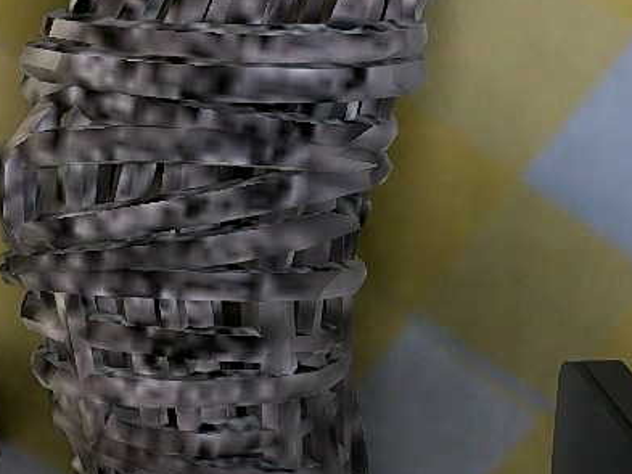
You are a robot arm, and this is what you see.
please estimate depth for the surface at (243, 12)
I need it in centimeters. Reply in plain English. The camera sees the surface at (243, 12) at a depth of 12.9 centimeters.
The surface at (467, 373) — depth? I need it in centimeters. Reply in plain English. The depth at the surface at (467, 373) is 18.0 centimeters.
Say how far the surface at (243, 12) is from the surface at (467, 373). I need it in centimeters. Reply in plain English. The actual distance between the surface at (243, 12) and the surface at (467, 373) is close to 7.8 centimeters.
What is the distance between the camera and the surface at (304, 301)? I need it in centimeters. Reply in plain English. The surface at (304, 301) appears at a camera distance of 14.3 centimeters.
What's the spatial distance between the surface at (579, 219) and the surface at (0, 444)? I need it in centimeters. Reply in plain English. The surface at (579, 219) and the surface at (0, 444) are 9.9 centimeters apart.
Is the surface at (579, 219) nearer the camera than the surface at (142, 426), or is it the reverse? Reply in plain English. Between the surface at (579, 219) and the surface at (142, 426), the one that comes first in depth is the surface at (142, 426).
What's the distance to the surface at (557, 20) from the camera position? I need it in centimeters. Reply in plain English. Relative to the camera, the surface at (557, 20) sits at a depth of 16.6 centimeters.
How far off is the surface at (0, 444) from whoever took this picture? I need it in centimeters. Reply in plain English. From the lens, the surface at (0, 444) is about 17.7 centimeters away.
